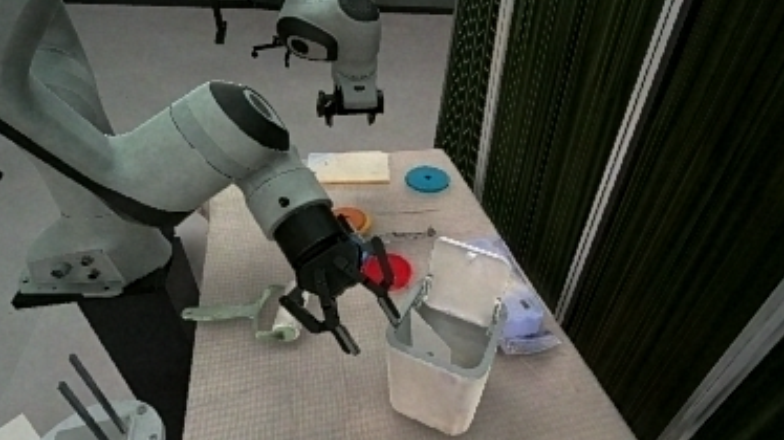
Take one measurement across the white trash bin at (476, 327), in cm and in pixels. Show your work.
Real span: about 26.2 cm
Opposite edges: (415, 418), (472, 247)
Span in the image = sqrt((472 - 415)^2 + (418 - 247)^2) = 180 px
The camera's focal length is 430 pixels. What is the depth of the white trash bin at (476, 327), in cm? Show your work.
Depth = focal length * real span / span in the image = 430 * 26.2 / 180 = 62.6 cm
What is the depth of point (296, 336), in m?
0.720
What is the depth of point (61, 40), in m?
0.610
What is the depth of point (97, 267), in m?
0.738
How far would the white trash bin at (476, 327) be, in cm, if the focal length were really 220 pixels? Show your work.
Depth = focal length * real span / span in the image = 220 * 26.2 / 180 = 32.0 cm
